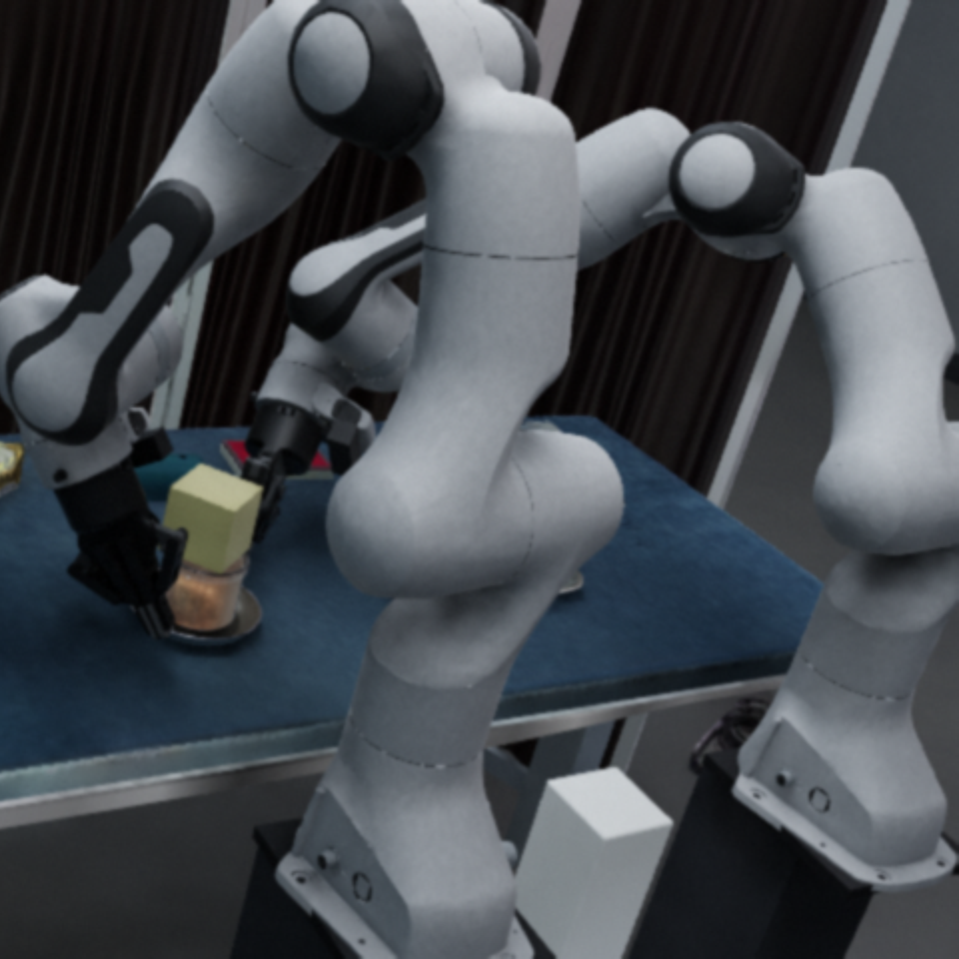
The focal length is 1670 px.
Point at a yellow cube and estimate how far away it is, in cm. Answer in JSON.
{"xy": [216, 540], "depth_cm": 160.5}
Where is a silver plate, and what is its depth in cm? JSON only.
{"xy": [248, 604], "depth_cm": 169.7}
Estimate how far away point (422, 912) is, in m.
1.25
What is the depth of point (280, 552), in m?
1.83
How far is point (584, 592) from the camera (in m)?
1.90
